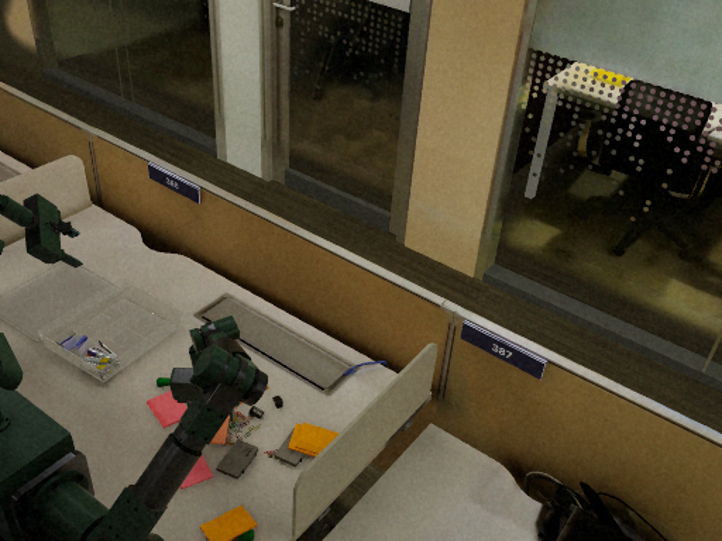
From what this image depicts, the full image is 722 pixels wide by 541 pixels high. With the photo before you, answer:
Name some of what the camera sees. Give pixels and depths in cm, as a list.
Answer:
- grey stamp pad case (231,467): 174.9 cm
- clear plastic container (136,310): 212.5 cm

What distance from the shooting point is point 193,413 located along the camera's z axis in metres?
1.283

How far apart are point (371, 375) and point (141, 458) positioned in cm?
62.3

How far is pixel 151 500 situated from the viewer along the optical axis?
1272mm

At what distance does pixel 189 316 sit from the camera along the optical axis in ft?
7.162

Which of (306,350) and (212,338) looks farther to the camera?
(306,350)

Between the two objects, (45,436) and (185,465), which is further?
(45,436)

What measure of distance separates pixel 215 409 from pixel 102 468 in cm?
62.1

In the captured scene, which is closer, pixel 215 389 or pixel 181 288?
pixel 215 389

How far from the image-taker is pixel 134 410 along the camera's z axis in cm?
188.4

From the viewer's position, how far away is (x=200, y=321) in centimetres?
216.6

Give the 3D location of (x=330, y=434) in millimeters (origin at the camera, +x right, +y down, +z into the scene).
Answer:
(-74, 400, 1843)

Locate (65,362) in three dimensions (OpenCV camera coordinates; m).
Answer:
(-0.782, 0.244, 2.003)

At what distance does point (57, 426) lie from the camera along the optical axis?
1.469 metres

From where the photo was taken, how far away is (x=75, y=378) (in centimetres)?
196.0

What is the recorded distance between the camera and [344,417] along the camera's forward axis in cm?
190.8

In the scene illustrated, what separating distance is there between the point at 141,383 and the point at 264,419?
13.49 inches

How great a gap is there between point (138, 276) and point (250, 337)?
448mm
